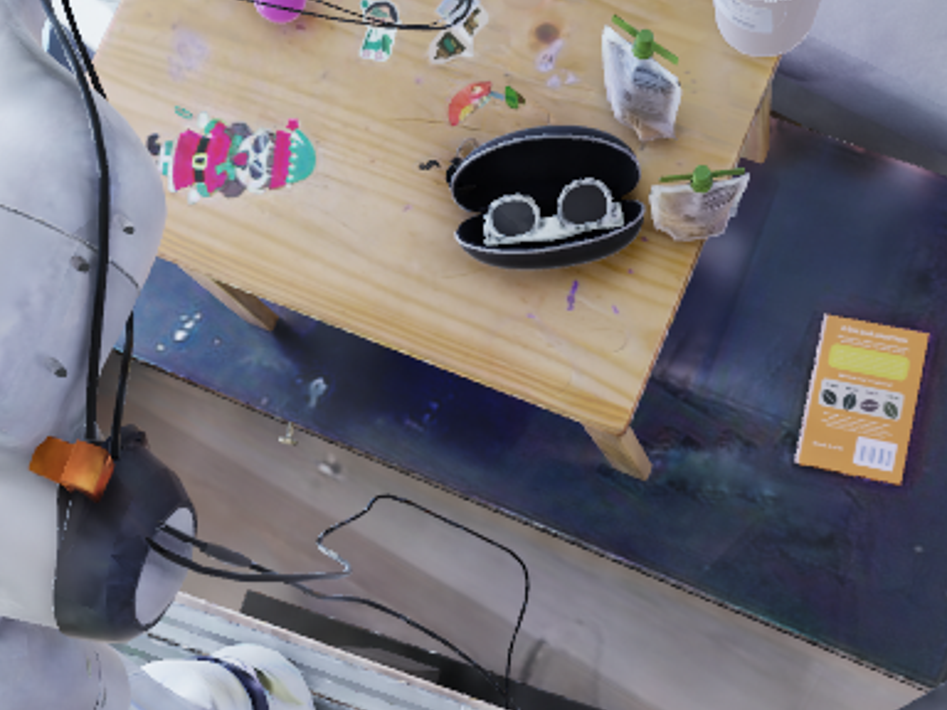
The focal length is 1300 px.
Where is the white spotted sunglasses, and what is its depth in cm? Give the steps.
Pixel: (575, 215)
Opposite edges: (483, 228), (611, 200)
Span in the image = √((611 - 483)² + (228 - 200)²) = 131 px
True span ≈ 11.2 cm
Depth = focal length × true span / span in the image = 1300 × 11.2 / 131 = 111.1 cm
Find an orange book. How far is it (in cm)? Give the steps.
Pixel: (881, 408)
Opposite edges: (847, 473), (877, 323)
Span in the image = √((877 - 847)² + (473 - 323)²) = 153 px
True span ≈ 19.2 cm
Depth = focal length × true span / span in the image = 1300 × 19.2 / 153 = 163.1 cm
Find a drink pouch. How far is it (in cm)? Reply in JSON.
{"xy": [649, 112], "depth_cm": 111.5}
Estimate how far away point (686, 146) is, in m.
1.14
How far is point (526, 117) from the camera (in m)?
1.17
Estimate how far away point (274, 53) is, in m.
1.22
